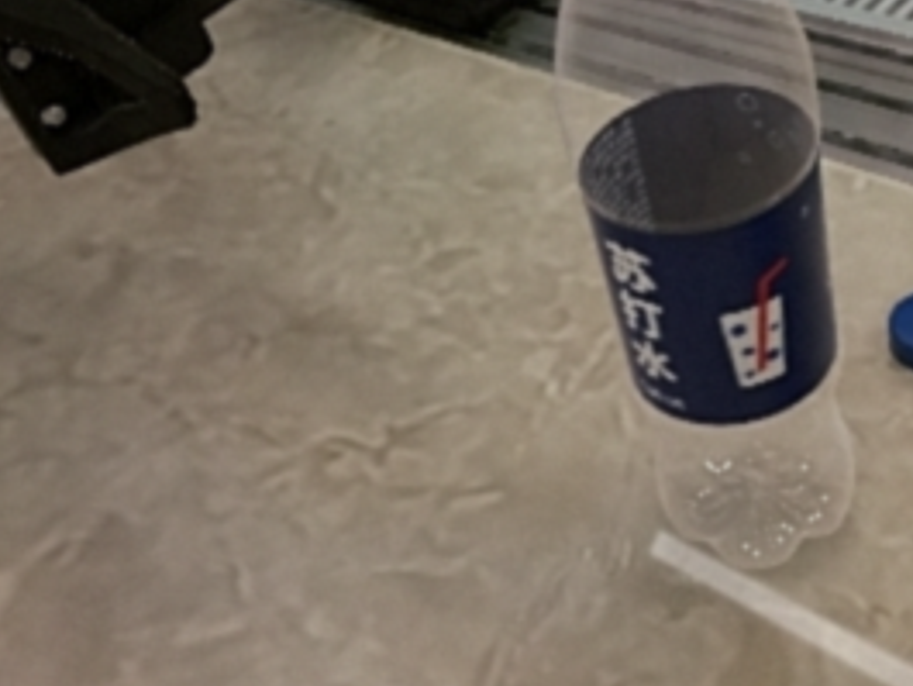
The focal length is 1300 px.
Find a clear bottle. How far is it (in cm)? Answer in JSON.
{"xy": [752, 415], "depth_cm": 34.3}
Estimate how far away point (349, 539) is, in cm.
44.1
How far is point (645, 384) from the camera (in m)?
0.350
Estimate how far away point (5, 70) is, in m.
0.388
